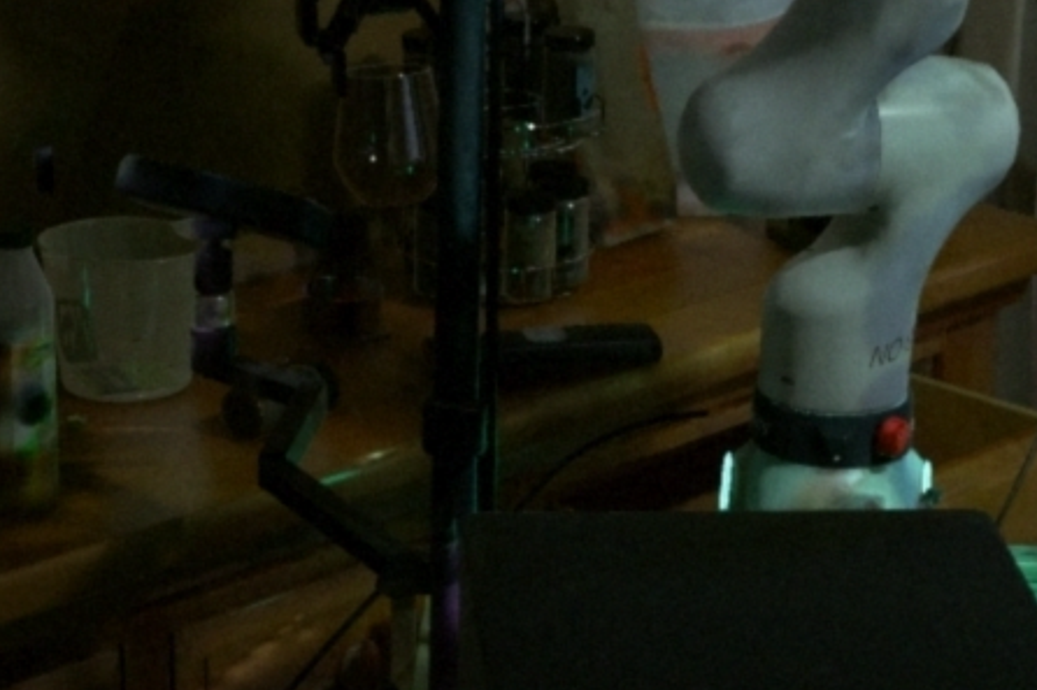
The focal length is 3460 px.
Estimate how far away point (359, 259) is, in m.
3.12
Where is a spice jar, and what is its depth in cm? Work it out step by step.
Pixel: (533, 245)
Edges: (530, 185), (530, 267)
Apparent size = 267 - 185 = 82 px
Actual size: about 7.1 cm
Distance = focal length * actual size / apparent size = 3460 * 7.1 / 82 = 299.6 cm
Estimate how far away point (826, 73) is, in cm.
238.6
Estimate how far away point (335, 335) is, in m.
2.92
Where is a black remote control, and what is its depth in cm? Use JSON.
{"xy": [603, 345], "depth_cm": 283.7}
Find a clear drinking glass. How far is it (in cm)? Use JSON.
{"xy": [380, 115], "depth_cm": 274.0}
